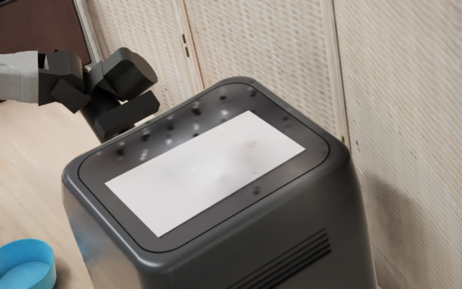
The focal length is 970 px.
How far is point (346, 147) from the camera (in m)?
1.113
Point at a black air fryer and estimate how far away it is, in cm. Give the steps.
Location: (289, 217)
Edge pixels: (61, 182), (360, 182)
Size in pixels = 360 - 61 = 299 px
True size: about 35.2 cm
Distance = focal length * true size / size in pixels = 970 * 35.2 / 299 = 114.2 cm
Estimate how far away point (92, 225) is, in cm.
112.0
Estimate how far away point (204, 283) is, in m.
1.046
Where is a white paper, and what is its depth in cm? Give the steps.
Location: (169, 195)
Edge pixels: (131, 210), (272, 126)
Size in pixels = sqrt((272 - 131)^2 + (210 - 126)^2) = 164 px
True size: about 19.9 cm
Distance = focal length * true size / size in pixels = 970 * 19.9 / 164 = 117.7 cm
